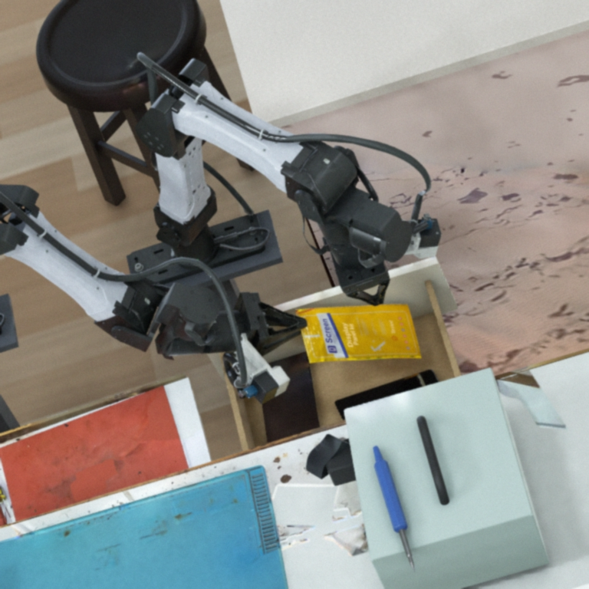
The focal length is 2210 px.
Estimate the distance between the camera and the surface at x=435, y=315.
3.12 meters
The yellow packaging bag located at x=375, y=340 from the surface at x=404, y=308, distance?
0.08 meters
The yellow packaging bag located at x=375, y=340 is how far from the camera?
3.12 meters
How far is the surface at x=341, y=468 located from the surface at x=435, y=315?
0.37 meters
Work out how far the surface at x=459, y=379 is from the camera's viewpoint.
2.82 meters
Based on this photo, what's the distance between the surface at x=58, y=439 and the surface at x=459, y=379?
0.64 meters
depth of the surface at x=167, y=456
3.08 meters
